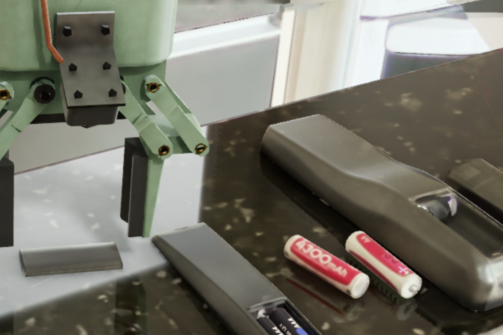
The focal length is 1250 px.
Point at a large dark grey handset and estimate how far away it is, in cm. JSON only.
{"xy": [492, 271], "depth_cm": 65.9}
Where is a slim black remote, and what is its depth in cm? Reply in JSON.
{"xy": [237, 306], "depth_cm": 63.2}
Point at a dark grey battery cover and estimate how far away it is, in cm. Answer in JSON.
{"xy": [87, 254], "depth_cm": 68.2}
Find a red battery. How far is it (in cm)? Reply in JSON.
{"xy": [381, 265], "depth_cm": 68.0}
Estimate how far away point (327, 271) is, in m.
0.674
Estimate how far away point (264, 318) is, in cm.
62.7
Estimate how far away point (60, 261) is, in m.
0.674
